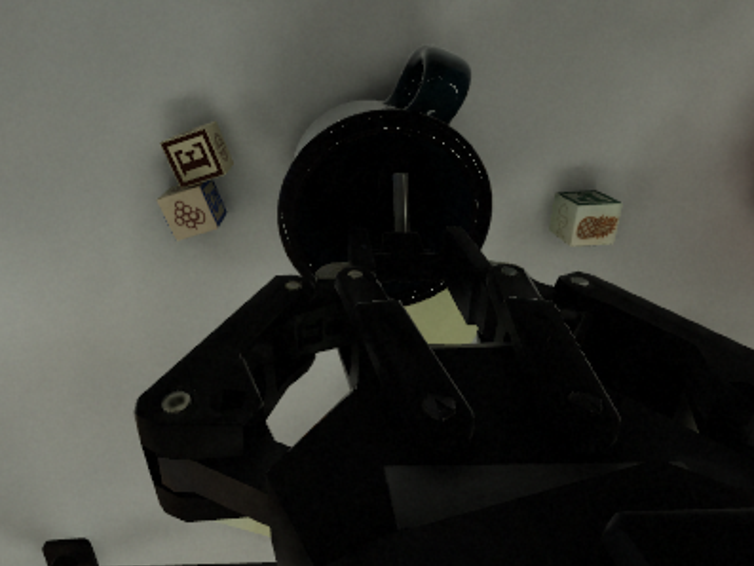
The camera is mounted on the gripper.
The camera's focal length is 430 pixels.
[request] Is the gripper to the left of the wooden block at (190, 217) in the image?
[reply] no
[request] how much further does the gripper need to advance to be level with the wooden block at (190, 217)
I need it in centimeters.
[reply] 10
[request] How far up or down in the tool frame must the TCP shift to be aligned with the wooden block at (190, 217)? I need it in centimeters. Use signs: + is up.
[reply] -2
